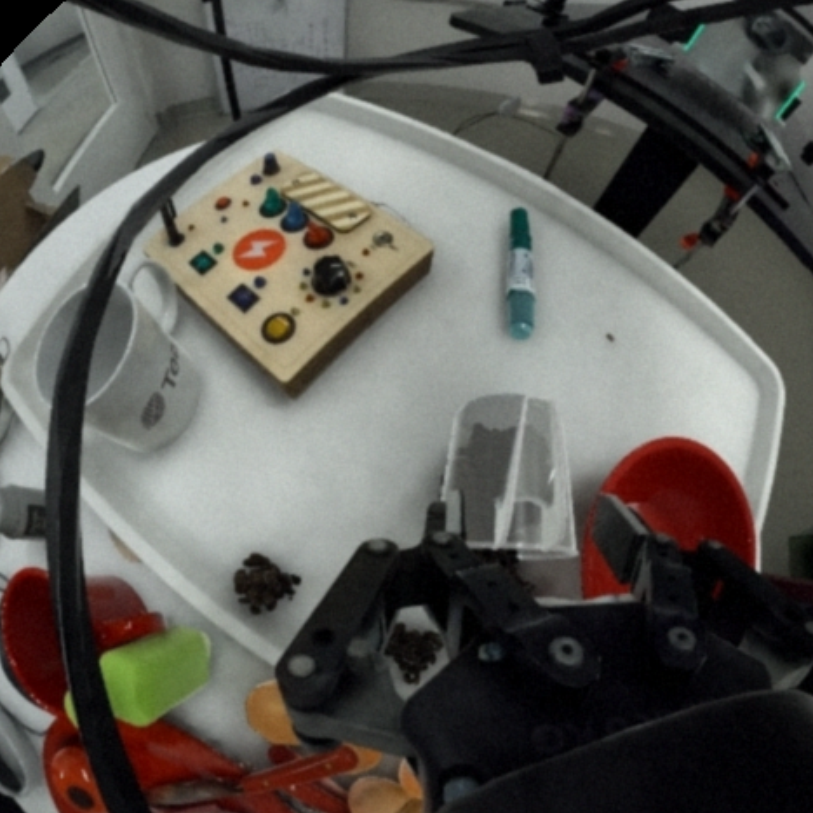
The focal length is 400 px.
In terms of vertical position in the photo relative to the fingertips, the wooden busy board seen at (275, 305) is further up.
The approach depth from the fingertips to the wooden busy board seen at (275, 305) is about 4.1 inches.
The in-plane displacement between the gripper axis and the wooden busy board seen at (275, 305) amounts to 5.9 inches left and 3.6 inches up.
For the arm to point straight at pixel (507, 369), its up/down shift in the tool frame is 1.6 inches up.
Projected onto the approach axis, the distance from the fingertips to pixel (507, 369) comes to 5.7 inches.
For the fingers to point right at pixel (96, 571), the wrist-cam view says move down.
